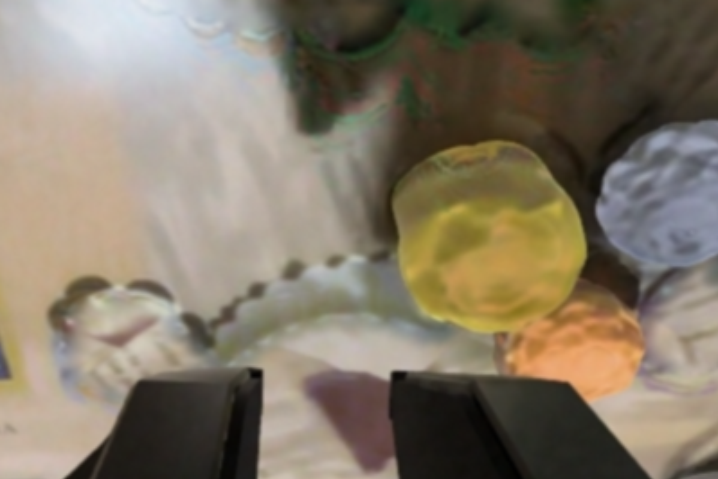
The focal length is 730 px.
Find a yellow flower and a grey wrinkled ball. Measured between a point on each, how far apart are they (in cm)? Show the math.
Yellow flower: pixel (450, 216), depth ≈ 10.7 cm
Grey wrinkled ball: pixel (711, 188), depth ≈ 10.4 cm
Offset across the image ≈ 3.7 cm
Depth offset = 10.7 − 10.4 = 0.3 cm
Straight-line distance = √(offset across the image² + depth offset²) = √(3.7² + 0.3²) = 3.7 cm
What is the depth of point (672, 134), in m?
0.107
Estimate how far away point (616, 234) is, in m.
0.114
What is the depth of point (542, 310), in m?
0.116
